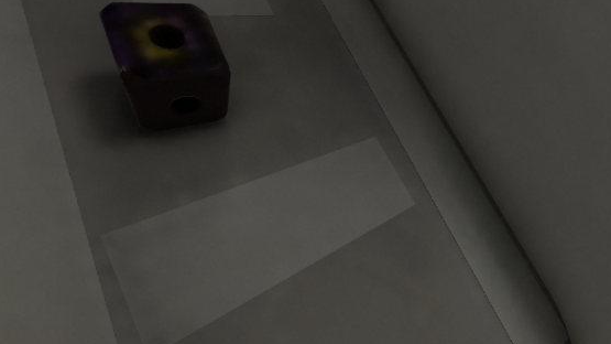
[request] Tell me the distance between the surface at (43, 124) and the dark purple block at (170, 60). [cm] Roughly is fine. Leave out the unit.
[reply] 6
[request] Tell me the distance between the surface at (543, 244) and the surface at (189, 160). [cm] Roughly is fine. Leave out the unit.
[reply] 20
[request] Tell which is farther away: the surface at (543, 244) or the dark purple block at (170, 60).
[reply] surface at (543, 244)
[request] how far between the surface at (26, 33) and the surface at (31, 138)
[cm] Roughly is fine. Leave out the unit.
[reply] 5
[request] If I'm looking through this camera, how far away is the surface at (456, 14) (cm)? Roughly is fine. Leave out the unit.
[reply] 17
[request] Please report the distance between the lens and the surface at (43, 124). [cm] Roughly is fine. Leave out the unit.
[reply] 13
